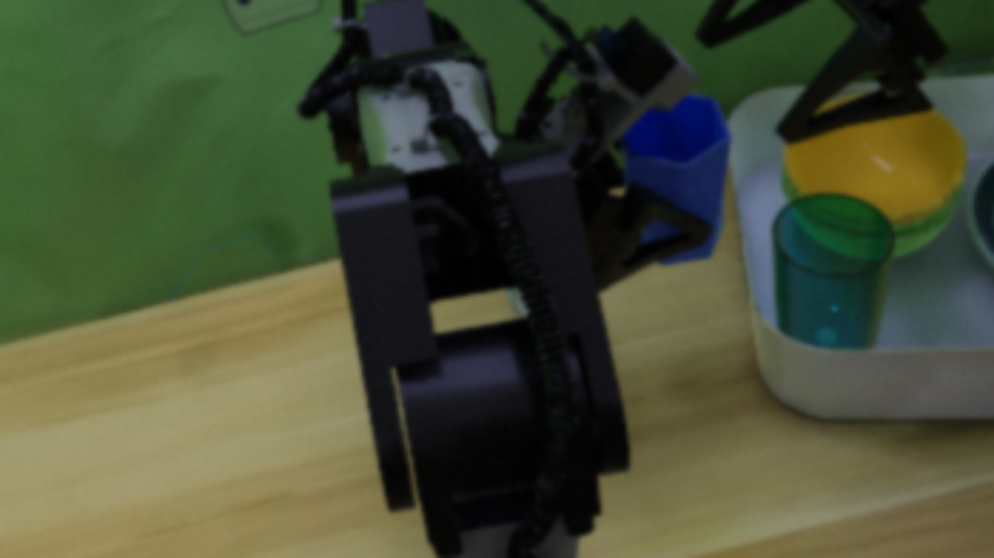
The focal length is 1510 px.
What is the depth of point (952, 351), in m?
0.92
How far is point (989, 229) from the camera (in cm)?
105.5
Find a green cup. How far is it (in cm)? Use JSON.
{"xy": [844, 288], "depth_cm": 95.0}
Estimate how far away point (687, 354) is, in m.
1.05
